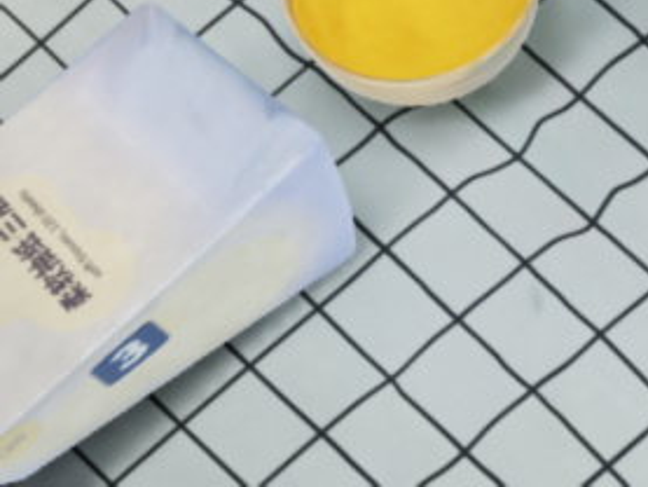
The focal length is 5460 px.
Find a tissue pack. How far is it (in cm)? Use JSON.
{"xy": [164, 200], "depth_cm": 230.1}
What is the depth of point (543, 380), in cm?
234.3
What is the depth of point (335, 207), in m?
2.345
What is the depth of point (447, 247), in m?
2.381
